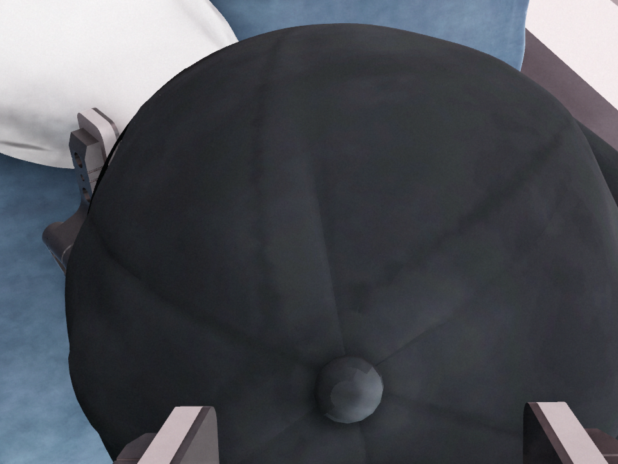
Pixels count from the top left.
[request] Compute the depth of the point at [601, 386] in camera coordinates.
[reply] ~0.187 metres.
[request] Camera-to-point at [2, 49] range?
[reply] ~0.317 metres.
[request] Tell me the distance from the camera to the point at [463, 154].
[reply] ~0.189 metres.
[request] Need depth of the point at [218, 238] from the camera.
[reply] ~0.194 metres.
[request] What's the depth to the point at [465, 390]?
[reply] ~0.181 metres.
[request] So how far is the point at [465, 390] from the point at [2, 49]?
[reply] ~0.233 metres.
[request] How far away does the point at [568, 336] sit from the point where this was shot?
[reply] ~0.182 metres.
